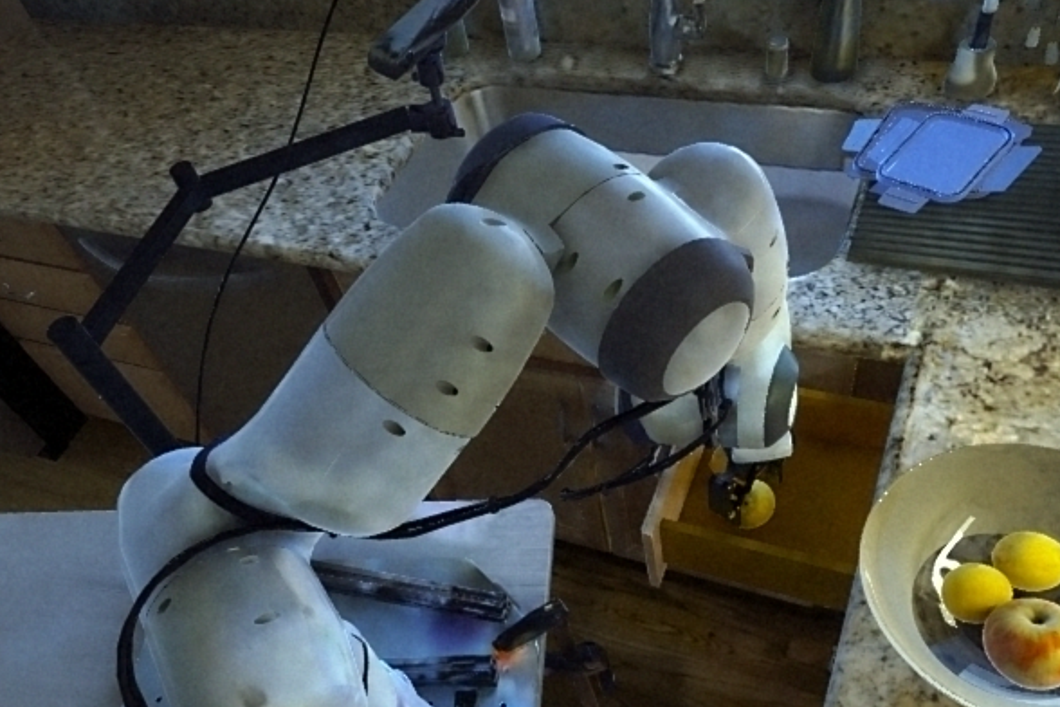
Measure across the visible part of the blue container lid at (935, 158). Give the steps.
Physical size: about 20.7 cm
Endpoints: (876, 173), (1029, 136)
Apparent size = sqrt((1029 - 876)^2 + (173 - 136)^2) = 157 px
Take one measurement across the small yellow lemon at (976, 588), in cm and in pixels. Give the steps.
Physical size: about 6.1 cm
Endpoints: (948, 613), (998, 570)
Apparent size = sqrt((998 - 948)^2 + (613 - 570)^2) = 66 px
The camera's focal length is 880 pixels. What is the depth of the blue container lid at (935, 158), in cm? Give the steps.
Depth = focal length * physical size / apparent size = 880 * 20.7 / 157 = 116.0 cm
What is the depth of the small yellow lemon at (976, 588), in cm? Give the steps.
Depth = focal length * physical size / apparent size = 880 * 6.1 / 66 = 81.3 cm
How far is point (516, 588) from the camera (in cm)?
98.6
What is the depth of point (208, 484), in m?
0.524
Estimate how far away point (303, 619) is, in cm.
51.7
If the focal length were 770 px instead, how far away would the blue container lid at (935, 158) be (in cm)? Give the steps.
Depth = focal length * physical size / apparent size = 770 * 20.7 / 157 = 101.5 cm
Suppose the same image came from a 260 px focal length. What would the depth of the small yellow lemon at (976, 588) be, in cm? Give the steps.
Depth = focal length * physical size / apparent size = 260 * 6.1 / 66 = 24.0 cm
